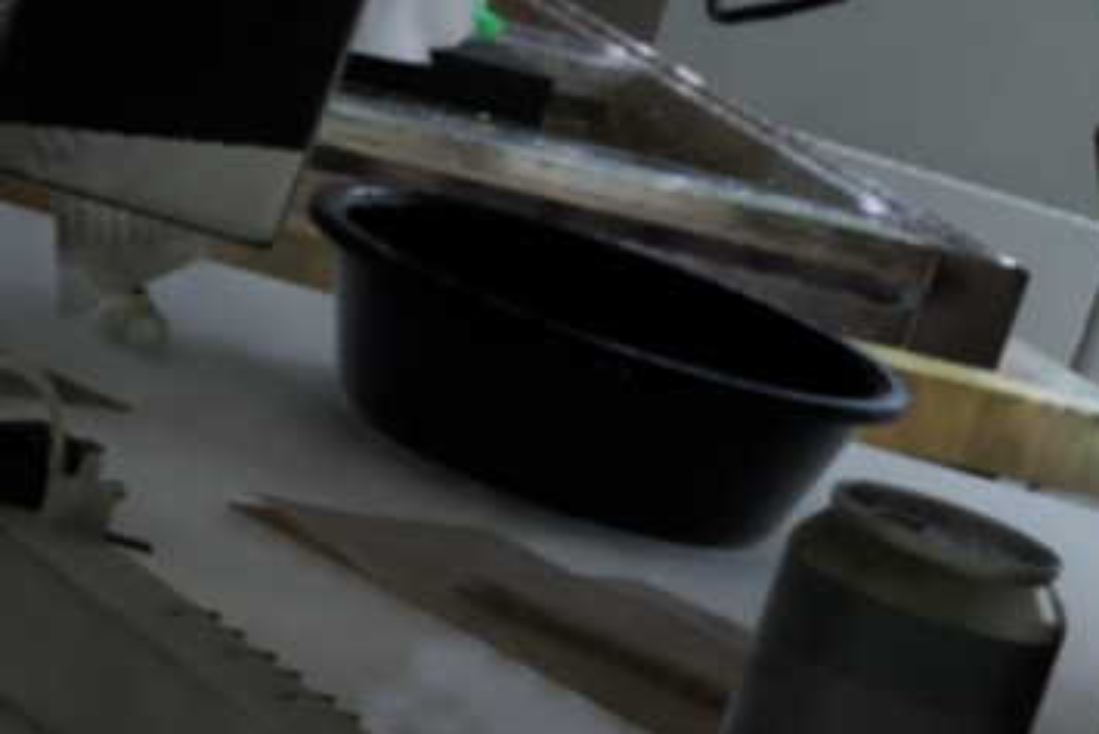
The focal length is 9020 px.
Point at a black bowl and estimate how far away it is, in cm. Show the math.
Location: (490, 345)
Opposite edges: (334, 293), (835, 460)
Size in the image = sqrt((835 - 334)**2 + (460 - 293)**2) = 528 px
Physical size ~ 15.0 cm
Distance = focal length * physical size / size in the image = 9020 * 15.0 / 528 = 256.2 cm
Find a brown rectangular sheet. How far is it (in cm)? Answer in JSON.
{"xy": [589, 614], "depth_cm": 239.0}
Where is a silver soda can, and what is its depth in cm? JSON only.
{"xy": [893, 682], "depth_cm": 198.8}
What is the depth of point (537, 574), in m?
2.43
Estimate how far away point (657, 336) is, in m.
2.66
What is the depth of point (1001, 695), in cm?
199.8
